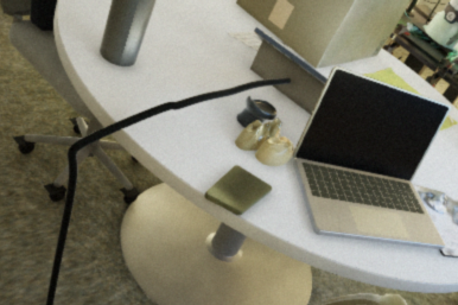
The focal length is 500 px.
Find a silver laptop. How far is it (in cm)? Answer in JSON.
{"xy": [343, 144], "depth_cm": 108.5}
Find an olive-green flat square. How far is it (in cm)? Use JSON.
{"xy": [240, 197], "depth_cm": 87.2}
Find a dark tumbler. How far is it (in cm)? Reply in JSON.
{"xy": [134, 16], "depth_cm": 95.8}
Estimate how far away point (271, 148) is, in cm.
99.6
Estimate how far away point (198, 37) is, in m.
1.29
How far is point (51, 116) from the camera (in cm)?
191.1
